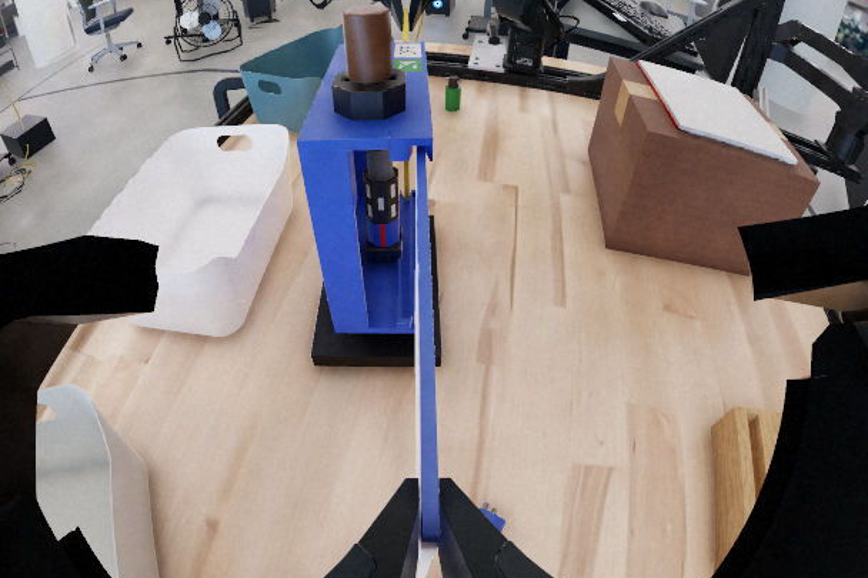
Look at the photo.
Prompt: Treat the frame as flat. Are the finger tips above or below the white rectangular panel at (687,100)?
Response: The finger tips appear below the white rectangular panel at (687,100) in the frame.

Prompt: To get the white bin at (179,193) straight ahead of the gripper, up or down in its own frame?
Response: To aim directly at the white bin at (179,193), the end effector must shift, in its own frame, up.

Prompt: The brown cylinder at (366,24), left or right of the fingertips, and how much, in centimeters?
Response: For the brown cylinder at (366,24): 2.3 centimeters to the left.

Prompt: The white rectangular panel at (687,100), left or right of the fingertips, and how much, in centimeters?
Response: For the white rectangular panel at (687,100): 24.6 centimeters to the right.

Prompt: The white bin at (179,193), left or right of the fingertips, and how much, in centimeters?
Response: For the white bin at (179,193): 23.6 centimeters to the left.

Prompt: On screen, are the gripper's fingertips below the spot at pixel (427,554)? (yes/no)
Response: No.

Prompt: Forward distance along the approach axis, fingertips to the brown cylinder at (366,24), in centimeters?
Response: 8.5 centimeters forward.

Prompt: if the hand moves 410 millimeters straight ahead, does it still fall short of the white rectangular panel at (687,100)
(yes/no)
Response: No

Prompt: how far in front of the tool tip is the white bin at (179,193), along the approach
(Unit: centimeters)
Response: Roughly 31.2 centimeters ahead of the tips.

